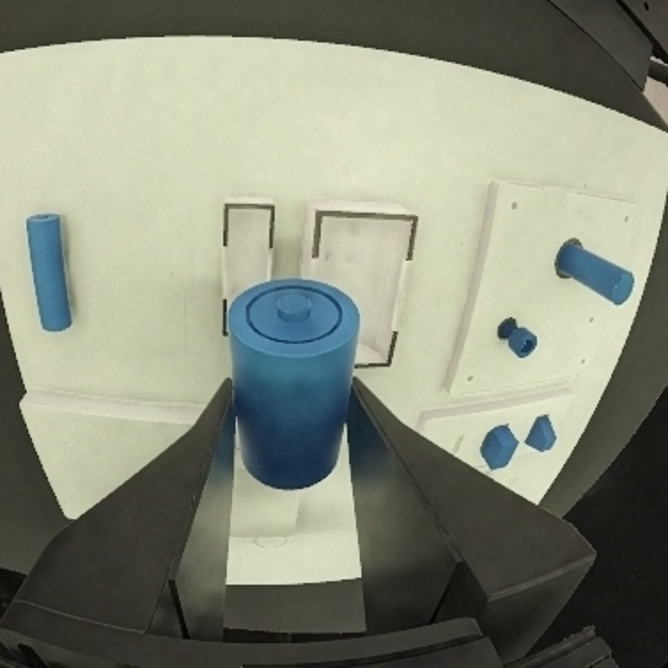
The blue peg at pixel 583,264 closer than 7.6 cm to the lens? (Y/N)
N

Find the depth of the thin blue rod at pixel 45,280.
12.9 cm

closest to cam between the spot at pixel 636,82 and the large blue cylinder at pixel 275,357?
the large blue cylinder at pixel 275,357

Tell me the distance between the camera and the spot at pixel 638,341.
26.2 cm

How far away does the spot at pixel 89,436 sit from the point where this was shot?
17.4 cm

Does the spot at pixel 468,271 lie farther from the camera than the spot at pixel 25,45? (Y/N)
Y

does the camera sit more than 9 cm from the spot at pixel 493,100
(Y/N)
Y

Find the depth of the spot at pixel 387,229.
15.6 cm

